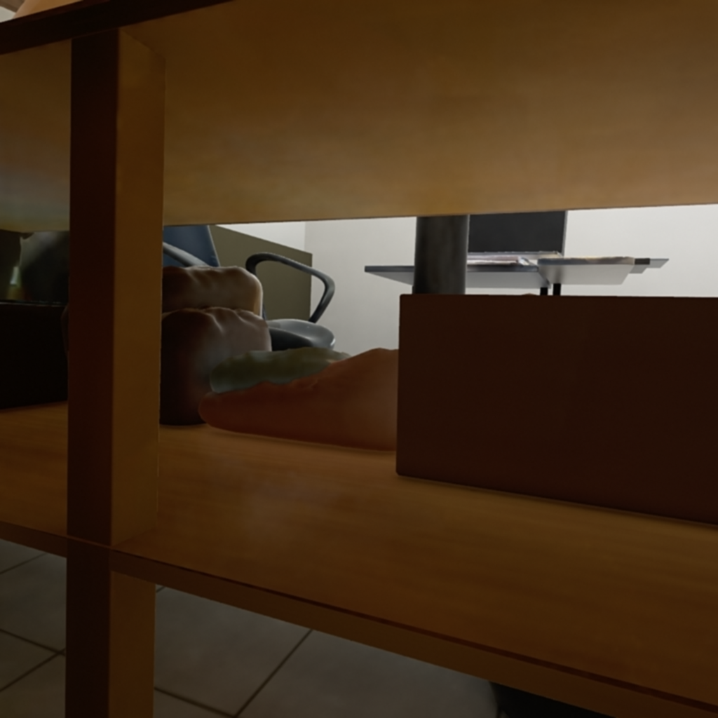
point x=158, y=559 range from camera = 40.2 centimetres
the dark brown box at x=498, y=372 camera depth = 58.6 centimetres
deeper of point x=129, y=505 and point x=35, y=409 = point x=35, y=409
